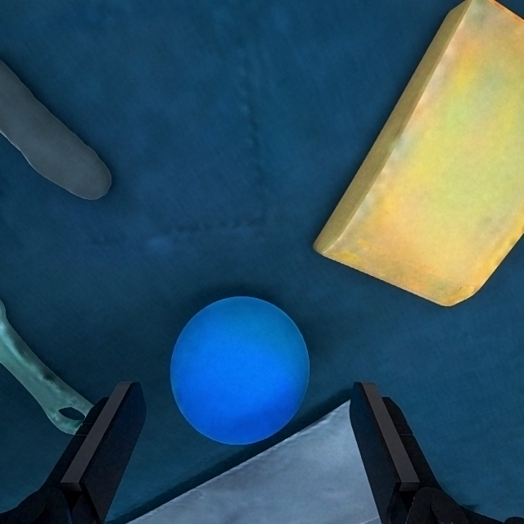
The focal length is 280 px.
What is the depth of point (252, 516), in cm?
20.3
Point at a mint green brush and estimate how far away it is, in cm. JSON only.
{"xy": [42, 389], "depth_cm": 17.3}
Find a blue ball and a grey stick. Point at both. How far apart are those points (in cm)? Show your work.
Blue ball: at (241, 394), depth ≈ 10.2 cm
Grey stick: at (94, 176), depth ≈ 11.3 cm
Offset in the image plane ≈ 10.2 cm
Depth offset = 11.3 - 10.2 = 1.1 cm
Distance = √(offset in the image plane² + depth offset²) = √(10.2² + 1.1²) = 10.3 cm
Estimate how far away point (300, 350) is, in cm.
12.0
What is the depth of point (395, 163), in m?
0.104
